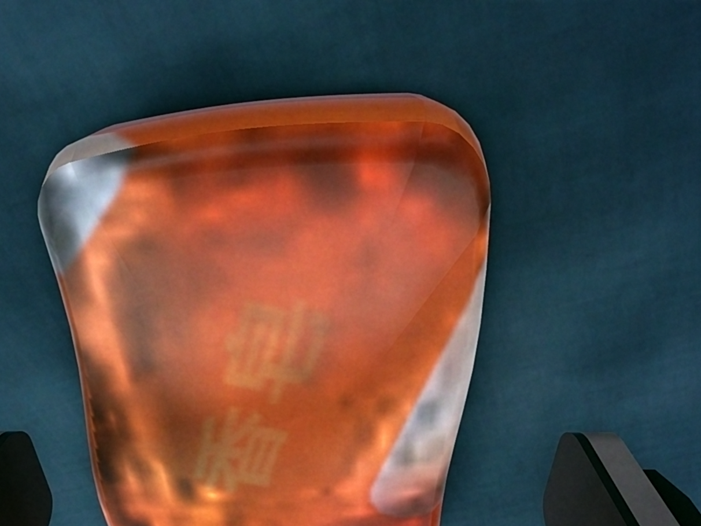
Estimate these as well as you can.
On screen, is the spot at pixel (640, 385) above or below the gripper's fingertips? above
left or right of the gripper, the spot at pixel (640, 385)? right
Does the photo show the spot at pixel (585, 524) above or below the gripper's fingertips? below
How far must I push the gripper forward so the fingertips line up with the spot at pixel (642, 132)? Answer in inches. 0.6 in
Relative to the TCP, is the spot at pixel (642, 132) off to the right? yes
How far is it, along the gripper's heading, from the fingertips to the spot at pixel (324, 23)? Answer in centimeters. 1.6 cm
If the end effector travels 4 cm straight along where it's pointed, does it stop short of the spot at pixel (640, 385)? no
